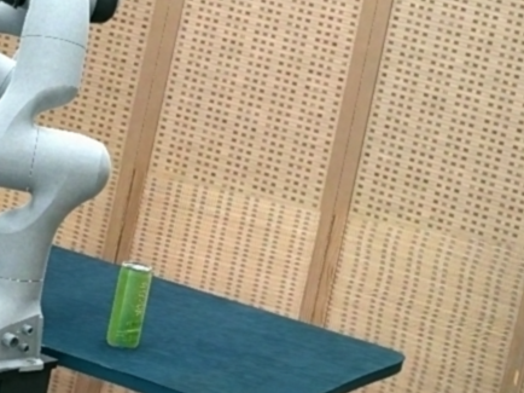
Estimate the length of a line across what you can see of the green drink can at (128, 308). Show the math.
Real span ≈ 15.4 cm
Opposite edges: (121, 348), (138, 262)
Span in pixels = √((138 - 121)² + (348 - 262)²) = 88 px
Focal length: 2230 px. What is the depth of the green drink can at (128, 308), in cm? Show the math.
Distance = focal length × real span / span in pixels = 2230 × 15.4 / 88 = 390.2 cm
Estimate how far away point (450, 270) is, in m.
4.51
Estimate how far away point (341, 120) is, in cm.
465.0
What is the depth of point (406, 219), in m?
4.57
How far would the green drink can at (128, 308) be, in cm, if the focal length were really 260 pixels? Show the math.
Distance = focal length × real span / span in pixels = 260 × 15.4 / 88 = 45.5 cm
